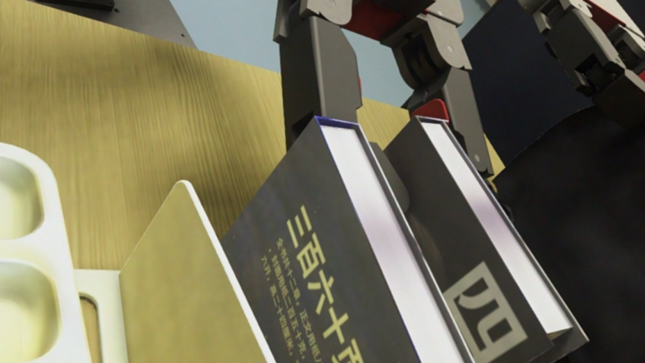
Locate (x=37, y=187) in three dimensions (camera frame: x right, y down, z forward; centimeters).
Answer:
(-14.9, 0.3, 30.0)

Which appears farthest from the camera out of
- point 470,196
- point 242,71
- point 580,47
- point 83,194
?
point 242,71

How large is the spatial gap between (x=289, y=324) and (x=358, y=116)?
55.9 centimetres

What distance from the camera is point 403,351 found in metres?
0.250

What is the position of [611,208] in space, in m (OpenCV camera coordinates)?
(0.289, 0.026, 0.604)

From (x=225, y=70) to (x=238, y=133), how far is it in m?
0.111

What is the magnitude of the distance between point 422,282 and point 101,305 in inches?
10.30

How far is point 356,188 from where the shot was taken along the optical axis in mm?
303

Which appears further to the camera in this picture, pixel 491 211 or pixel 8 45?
pixel 8 45

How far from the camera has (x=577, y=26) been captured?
604 mm

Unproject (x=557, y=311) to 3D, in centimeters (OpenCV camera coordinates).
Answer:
(12.5, 6.9, 32.1)

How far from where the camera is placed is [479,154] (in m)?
0.441

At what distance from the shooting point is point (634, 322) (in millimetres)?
553

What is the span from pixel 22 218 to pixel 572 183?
21.65 inches

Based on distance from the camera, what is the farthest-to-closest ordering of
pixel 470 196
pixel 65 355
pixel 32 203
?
1. pixel 470 196
2. pixel 32 203
3. pixel 65 355

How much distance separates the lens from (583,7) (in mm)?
638

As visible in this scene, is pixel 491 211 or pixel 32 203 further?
pixel 491 211

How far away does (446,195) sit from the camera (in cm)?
35.5

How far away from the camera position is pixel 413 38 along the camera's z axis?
1.557 feet

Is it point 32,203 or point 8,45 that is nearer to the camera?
point 32,203

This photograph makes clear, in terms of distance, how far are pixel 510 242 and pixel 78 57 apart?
467 millimetres

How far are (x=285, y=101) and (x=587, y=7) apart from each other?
0.431m

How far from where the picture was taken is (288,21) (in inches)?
16.21
